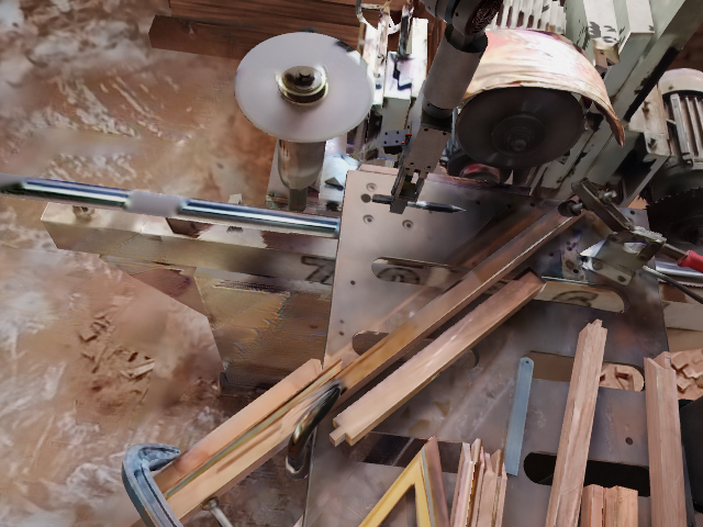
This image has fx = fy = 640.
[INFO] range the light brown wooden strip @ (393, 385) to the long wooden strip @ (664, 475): 36.9 centimeters
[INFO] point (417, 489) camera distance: 82.2 centimeters
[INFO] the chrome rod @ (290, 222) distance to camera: 111.4 centimeters
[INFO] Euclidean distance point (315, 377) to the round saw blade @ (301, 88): 52.2 centimeters
